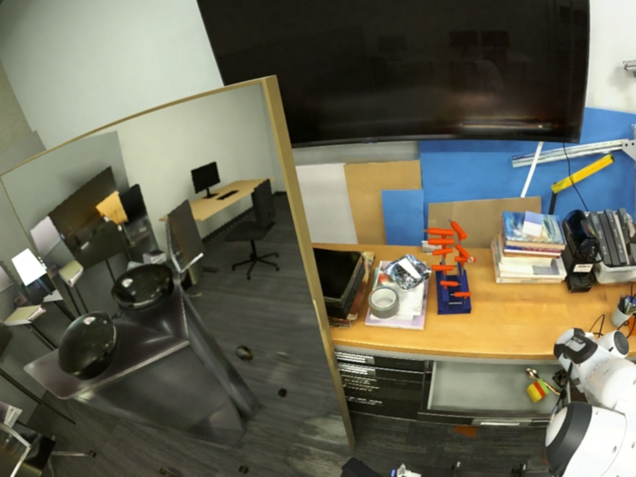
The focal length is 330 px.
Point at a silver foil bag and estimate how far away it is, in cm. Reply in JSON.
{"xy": [418, 273], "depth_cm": 113.9}
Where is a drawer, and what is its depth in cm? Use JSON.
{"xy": [418, 376], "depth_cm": 113.5}
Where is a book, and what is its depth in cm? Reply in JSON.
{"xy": [551, 231], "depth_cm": 102.0}
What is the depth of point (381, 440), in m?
1.601
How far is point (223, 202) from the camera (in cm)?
88.3
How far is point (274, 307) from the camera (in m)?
1.059
